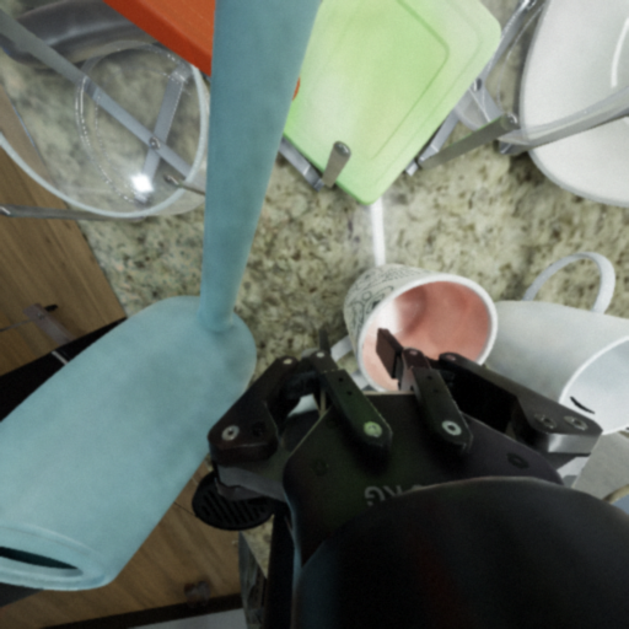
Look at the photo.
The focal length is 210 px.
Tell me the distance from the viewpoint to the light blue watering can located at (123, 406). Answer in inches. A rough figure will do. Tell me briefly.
4 in.
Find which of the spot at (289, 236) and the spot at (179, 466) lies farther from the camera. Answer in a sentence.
The spot at (289, 236) is the more distant one.
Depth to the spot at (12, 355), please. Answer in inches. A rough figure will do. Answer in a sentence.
The camera is 46 in from the spot at (12, 355).
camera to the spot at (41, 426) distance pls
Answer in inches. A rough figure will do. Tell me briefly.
Approximately 4 in.
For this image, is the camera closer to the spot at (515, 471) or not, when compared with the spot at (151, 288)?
yes
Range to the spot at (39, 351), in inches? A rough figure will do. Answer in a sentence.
The depth is 46 in.
